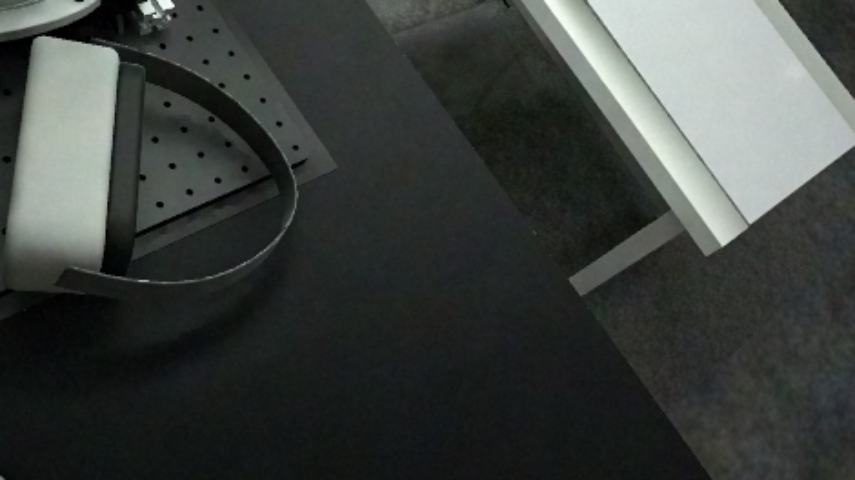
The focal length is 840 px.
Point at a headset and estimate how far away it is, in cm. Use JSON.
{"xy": [75, 166], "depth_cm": 54.0}
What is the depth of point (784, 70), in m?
1.764
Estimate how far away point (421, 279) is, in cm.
72.8
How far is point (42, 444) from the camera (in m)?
0.543
